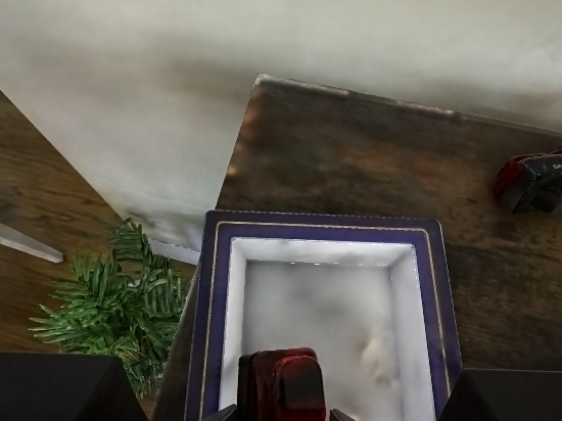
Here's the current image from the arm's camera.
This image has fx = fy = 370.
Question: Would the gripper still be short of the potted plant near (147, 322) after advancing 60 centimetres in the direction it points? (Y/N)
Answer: N.

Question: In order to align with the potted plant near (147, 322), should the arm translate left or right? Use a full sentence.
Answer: Compared with the jaws, the potted plant near (147, 322) is off to the left.

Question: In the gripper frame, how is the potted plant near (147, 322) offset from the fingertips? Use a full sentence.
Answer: In the gripper's frame, the offset from the fingertips to the potted plant near (147, 322) is 19.9 centimetres to the left, 22.9 centimetres down and 33.2 centimetres forward.

